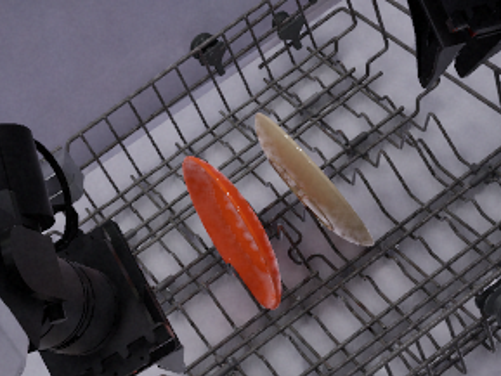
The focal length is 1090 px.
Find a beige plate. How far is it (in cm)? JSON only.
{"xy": [286, 151], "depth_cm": 89.4}
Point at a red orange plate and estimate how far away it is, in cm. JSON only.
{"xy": [233, 219], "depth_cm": 97.0}
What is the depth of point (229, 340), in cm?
97.4
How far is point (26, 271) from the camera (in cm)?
53.1
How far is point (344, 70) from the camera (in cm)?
112.7
